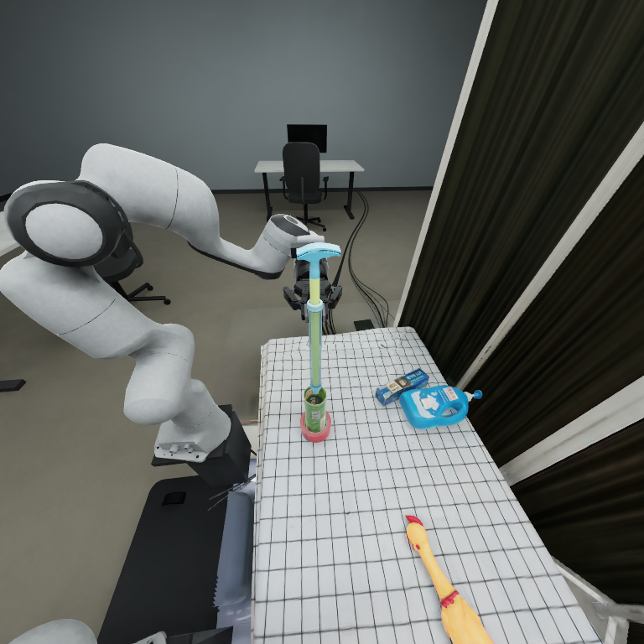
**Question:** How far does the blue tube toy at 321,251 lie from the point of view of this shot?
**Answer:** 37.6 centimetres

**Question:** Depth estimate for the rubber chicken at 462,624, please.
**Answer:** 46.9 centimetres

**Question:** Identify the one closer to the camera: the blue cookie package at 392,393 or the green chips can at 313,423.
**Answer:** the green chips can

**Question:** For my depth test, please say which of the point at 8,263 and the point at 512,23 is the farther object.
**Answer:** the point at 512,23

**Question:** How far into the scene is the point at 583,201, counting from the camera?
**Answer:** 72.5 centimetres

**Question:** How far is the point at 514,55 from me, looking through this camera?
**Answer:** 75.4 centimetres

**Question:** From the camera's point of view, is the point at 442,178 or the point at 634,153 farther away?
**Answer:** the point at 442,178

